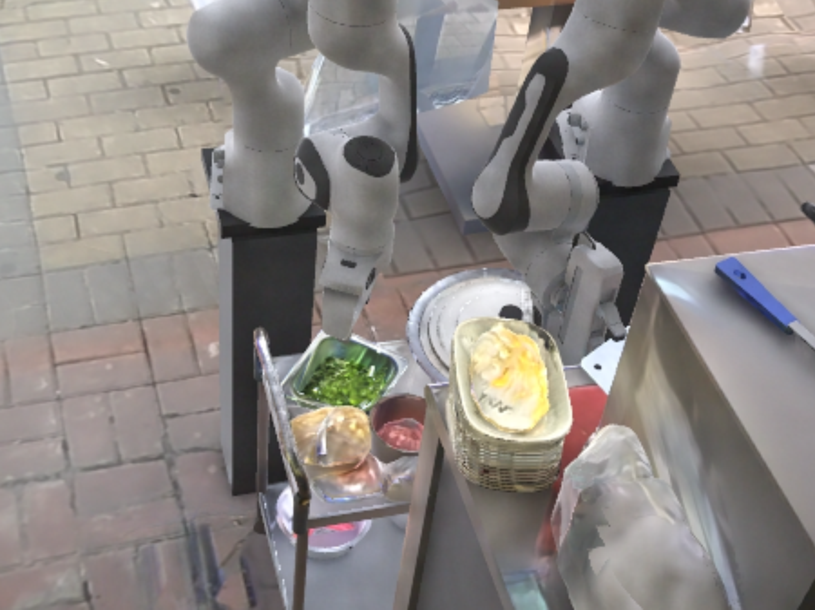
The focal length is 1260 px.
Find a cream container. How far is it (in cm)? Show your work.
Pixel: (551, 424)
Endpoints: (458, 385), (564, 374)
Size in the image = sqrt((564 - 458)^2 + (385 - 374)^2) = 107 px
Physical size ≈ 13.1 cm
Depth = focal length * physical size / size in the image = 1260 * 13.1 / 107 = 154.3 cm
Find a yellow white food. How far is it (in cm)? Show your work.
Pixel: (515, 381)
Endpoints: (471, 382), (546, 378)
Size in the image = sqrt((546 - 471)^2 + (382 - 378)^2) = 75 px
Physical size ≈ 8.9 cm
Depth = focal length * physical size / size in the image = 1260 * 8.9 / 75 = 149.5 cm
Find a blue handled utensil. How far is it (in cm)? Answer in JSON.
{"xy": [772, 310], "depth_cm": 124.7}
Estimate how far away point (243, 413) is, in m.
2.295
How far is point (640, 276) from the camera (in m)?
2.282
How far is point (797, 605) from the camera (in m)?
1.101
